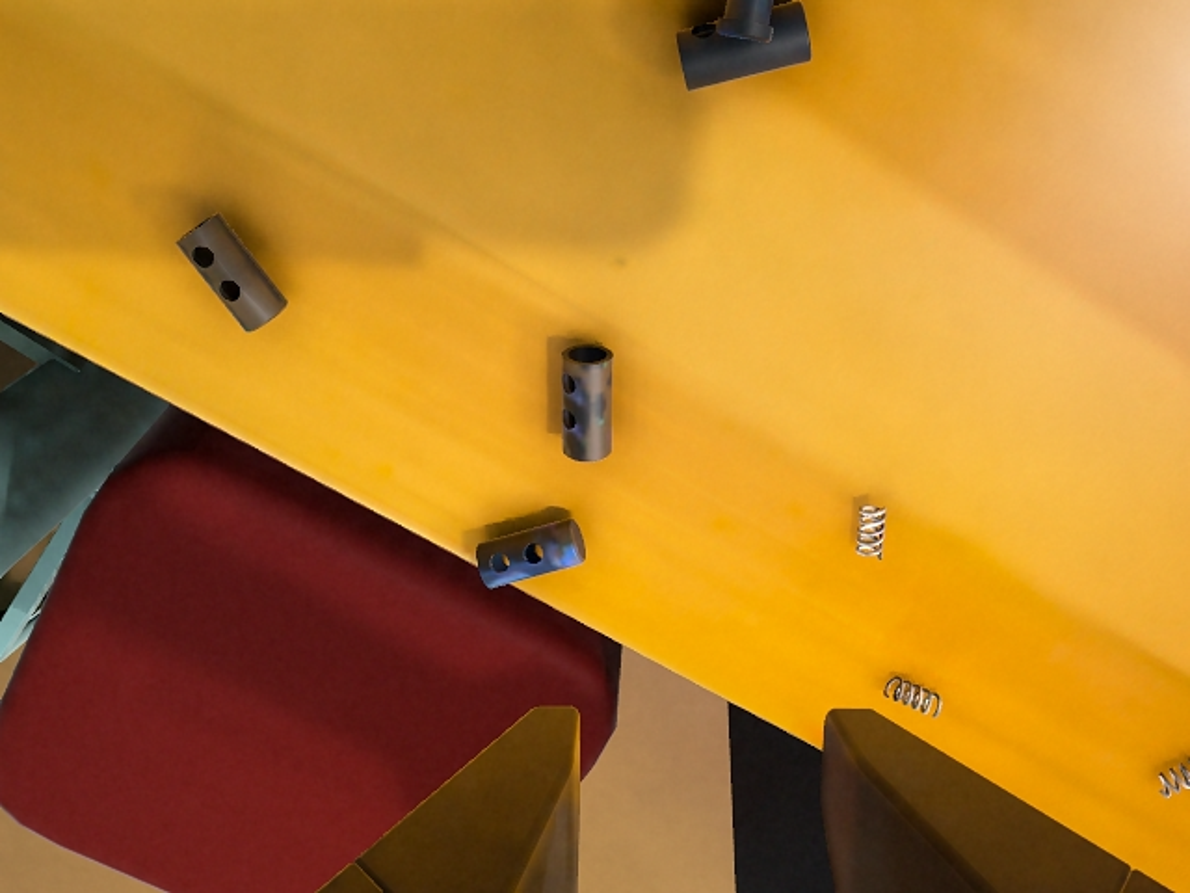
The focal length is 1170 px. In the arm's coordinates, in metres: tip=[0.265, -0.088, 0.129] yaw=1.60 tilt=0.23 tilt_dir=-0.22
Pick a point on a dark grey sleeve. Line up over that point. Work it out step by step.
Dark grey sleeve: at (737, 60)
Going straight down, the gripper lands at: (696, 341)
Offset right in the picture ≈ 0.004 m
Offset up in the picture ≈ 0.047 m
Picture right, in the arm's axes = (cos(yaw), sin(yaw)) = (cos(1.60), sin(1.60)) = (-0.029, 1.000)
Picture up, in the arm's axes = (-sin(yaw), cos(yaw)) = (-1.000, -0.029)
Move = offset right × picture right + offset up × picture up = 0.004 × (-0.029, 1.000) + 0.047 × (-1.000, -0.029) = (-0.047, 0.003) m
Goal = tip + move = (0.265, -0.088) + (-0.047, 0.003) = (0.218, -0.085) m
Distance to move = √((-0.047)² + 0.003²) = 0.047 m
Lined up to begin with (within 0.02 m)? 0.047 ≥ 0.02, so no
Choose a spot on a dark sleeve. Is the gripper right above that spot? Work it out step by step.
Dark sleeve: at (579, 423)
Going straight down, the gripper lands at: (696, 341)
Offset right in the picture ≈ -0.018 m
Offset up in the picture ≈ -0.011 m
Picture right, in the arm's axes = (cos(yaw), sin(yaw)) = (cos(1.60), sin(1.60)) = (-0.029, 1.000)
Picture up, in the arm's axes = (-sin(yaw), cos(yaw)) = (-1.000, -0.029)
Move = offset right × picture right + offset up × picture up = -0.018 × (-0.029, 1.000) + (-0.011) × (-1.000, -0.029) = (0.012, -0.018) m
Goal = tip + move = (0.265, -0.088) + (0.012, -0.018) = (0.277, -0.106) m
Distance to move = √(0.012² + (-0.018)²) = 0.022 m
Lined up (within 0.02 m)? 0.022 ≥ 0.02, so no
